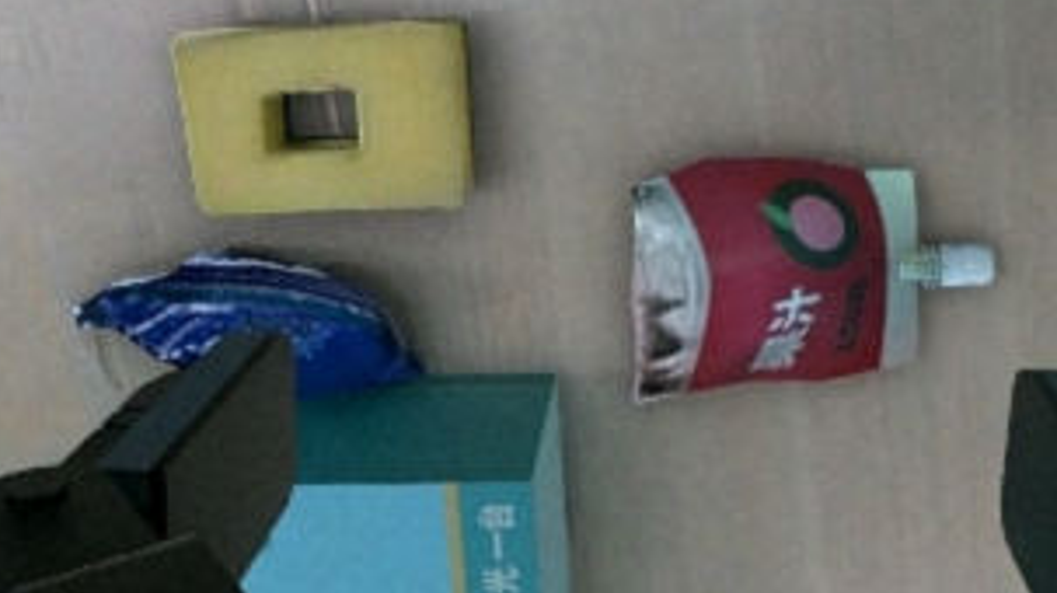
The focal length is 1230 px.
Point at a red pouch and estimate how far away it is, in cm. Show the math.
Pixel: (723, 235)
Edges: (631, 280), (941, 268)
Apparent size = √((941 - 631)² + (280 - 268)²) = 310 px
True size ≈ 11.4 cm
Depth = focal length · true size / apparent size = 1230 · 11.4 / 310 = 45.2 cm
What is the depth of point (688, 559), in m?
0.495
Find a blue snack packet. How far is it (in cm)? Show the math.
Pixel: (172, 326)
Edges: (115, 283), (422, 364)
Apparent size = √((422 - 115)² + (364 - 283)²) = 318 px
True size ≈ 11.8 cm
Depth = focal length · true size / apparent size = 1230 · 11.8 / 318 = 45.6 cm
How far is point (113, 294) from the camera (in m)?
0.461
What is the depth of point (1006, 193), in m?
0.463
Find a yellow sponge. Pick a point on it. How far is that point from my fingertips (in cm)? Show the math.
Where the fingertips would meet: pixel (650, 404), depth ≈ 15.3 cm
Yellow sponge: pixel (242, 68), depth ≈ 43.1 cm
Forward = object depth - fingertip depth = 43.1 - 15.3 = 27.8 cm
Right of the fingertips ≈ -14.1 cm
Down from the fingertips ≈ -5.7 cm
Total distance = √(forward² + right² + down²) = √(27.8² + (-14.1)² + (-5.7)²) = 31.7 cm
